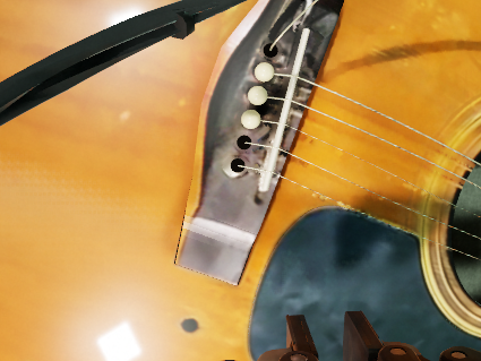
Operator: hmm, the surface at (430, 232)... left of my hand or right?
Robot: Right!
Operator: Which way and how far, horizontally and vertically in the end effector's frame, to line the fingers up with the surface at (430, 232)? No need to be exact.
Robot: You'd move 6 centimeters right and 4 centimeters up.
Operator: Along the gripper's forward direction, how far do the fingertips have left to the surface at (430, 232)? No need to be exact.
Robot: 4 centimeters from the fingertips.
